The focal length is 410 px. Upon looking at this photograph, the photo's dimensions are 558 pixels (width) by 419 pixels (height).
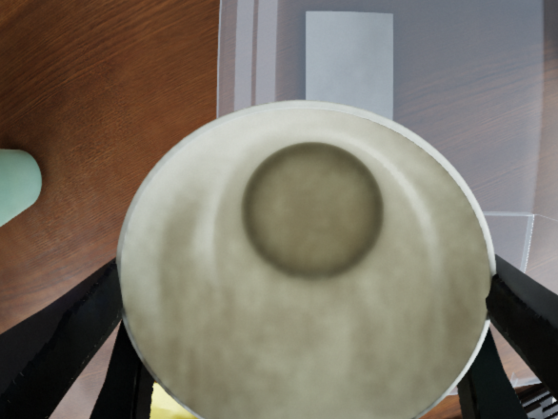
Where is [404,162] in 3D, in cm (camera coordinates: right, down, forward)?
(2.9, -1.1, 9.1)

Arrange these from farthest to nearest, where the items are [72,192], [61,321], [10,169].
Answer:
[72,192] > [10,169] > [61,321]

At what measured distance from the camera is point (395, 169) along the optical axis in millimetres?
107

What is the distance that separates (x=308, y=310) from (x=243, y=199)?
48 mm

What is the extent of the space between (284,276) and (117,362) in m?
0.082

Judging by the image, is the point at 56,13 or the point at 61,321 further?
the point at 56,13

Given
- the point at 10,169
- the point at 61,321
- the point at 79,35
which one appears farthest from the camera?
the point at 79,35

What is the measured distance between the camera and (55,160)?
349 millimetres

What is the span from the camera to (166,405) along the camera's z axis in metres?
0.401

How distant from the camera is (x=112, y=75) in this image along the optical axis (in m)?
0.328

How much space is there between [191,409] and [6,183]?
0.296 metres

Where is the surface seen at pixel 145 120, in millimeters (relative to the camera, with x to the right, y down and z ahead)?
(-116, -76, 336)

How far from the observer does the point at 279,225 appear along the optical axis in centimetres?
15.8

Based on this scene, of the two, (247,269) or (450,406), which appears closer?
(247,269)

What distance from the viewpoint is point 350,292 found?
14.2 centimetres

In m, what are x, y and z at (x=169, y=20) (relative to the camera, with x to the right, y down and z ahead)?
(-0.096, -0.159, 0.315)

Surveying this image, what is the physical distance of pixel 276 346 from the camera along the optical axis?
11.9 cm

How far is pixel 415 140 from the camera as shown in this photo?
6.6cm

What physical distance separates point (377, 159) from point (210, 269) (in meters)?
0.060

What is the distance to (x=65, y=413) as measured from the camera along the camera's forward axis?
0.425 m

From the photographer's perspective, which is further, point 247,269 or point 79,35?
point 79,35

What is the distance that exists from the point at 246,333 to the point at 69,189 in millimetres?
308

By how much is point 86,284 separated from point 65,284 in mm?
360
